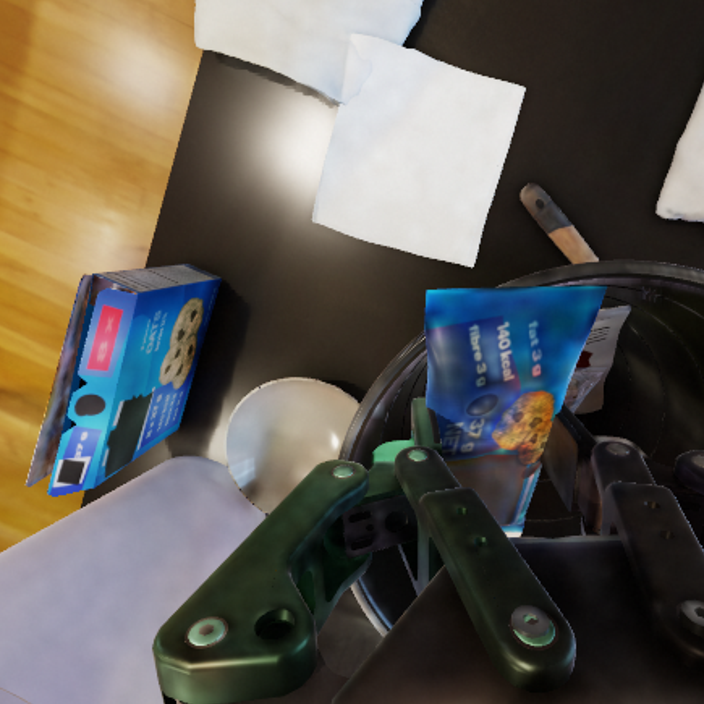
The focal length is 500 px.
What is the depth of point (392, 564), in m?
0.328
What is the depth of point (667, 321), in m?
0.331
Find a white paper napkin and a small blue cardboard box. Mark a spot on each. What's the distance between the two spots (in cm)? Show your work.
White paper napkin: at (400, 159), depth ≈ 47.1 cm
Small blue cardboard box: at (159, 327), depth ≈ 43.4 cm
Gap in the image plane ≈ 26.7 cm
Depth gap = 47.1 − 43.4 = 3.7 cm
Straight-line distance = √(gap in the image plane² + depth gap²) = √(26.7² + 3.7²) = 27.0 cm
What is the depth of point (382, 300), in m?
0.513
